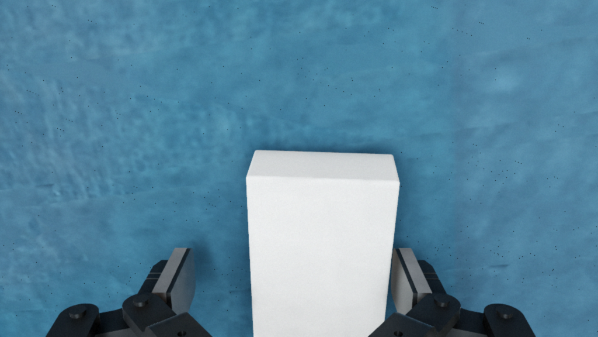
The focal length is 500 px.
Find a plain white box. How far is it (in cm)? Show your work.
Pixel: (300, 273)
Edges: (249, 243), (393, 243)
Size in the image = 393 - 249 = 144 px
True size ≈ 5.6 cm
Distance = focal length · true size / size in the image = 500 · 5.6 / 144 = 19.4 cm
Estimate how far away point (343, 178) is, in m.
0.180
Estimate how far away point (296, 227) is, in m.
0.190
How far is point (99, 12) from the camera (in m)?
0.182
